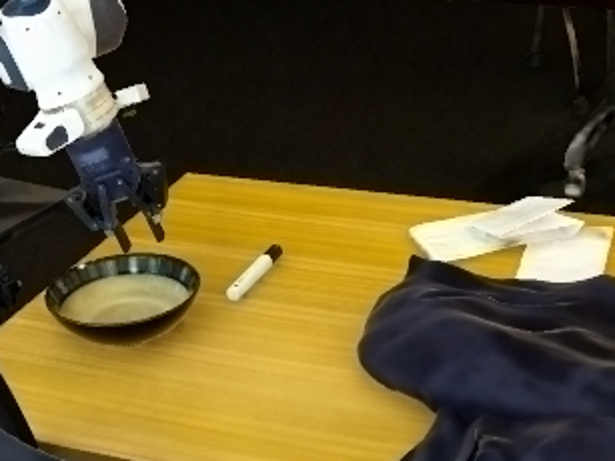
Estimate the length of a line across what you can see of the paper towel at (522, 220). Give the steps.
Real size ≈ 12.5 cm
Edges: (473, 227), (562, 215)
Size in pixels = sqrt((562 - 473)^2 + (227 - 215)^2) = 90 px
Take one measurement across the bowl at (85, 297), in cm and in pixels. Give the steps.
Real size ≈ 19.9 cm
Edges: (44, 299), (196, 299)
Size in pixels = 196 - 44 = 152 px
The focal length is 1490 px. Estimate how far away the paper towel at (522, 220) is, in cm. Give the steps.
Depth = focal length * real size / size in pixels = 1490 * 12.5 / 90 = 206.9 cm
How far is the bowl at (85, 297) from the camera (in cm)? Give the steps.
Depth = focal length * real size / size in pixels = 1490 * 19.9 / 152 = 195.1 cm
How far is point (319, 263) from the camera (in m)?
2.06
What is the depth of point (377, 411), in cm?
169.9
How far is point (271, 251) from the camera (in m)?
2.07
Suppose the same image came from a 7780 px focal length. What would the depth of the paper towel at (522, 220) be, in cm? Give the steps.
Depth = focal length * real size / size in pixels = 7780 * 12.5 / 90 = 1080.6 cm
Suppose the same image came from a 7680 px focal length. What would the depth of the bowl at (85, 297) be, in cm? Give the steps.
Depth = focal length * real size / size in pixels = 7680 * 19.9 / 152 = 1005.5 cm
